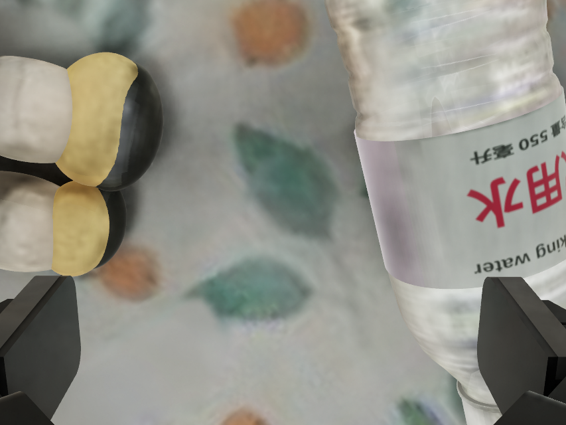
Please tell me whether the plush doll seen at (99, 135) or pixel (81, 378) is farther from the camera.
Pixel (81, 378).
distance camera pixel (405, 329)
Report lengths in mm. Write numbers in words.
Two hundred fifty-three millimetres.
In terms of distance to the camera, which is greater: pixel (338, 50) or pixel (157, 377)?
Pixel (157, 377).
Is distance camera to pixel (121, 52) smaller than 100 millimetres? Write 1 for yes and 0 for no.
0
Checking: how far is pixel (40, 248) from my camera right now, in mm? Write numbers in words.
Two hundred ten millimetres.
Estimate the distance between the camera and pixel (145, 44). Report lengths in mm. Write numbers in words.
Two hundred twenty-six millimetres.
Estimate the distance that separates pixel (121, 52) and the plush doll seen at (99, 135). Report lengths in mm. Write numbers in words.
Forty-one millimetres.
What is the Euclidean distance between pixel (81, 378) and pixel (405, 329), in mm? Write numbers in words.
One hundred twenty-one millimetres.
